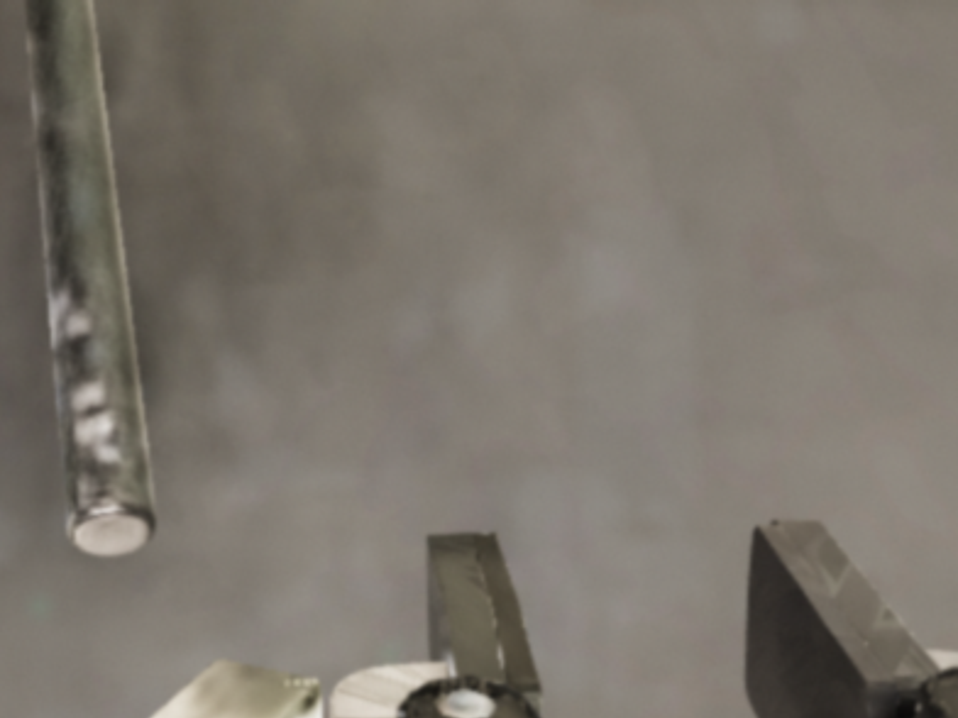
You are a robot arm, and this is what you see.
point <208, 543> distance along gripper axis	5.8 cm
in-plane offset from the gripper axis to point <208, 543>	left by 5.1 cm, down by 1.7 cm
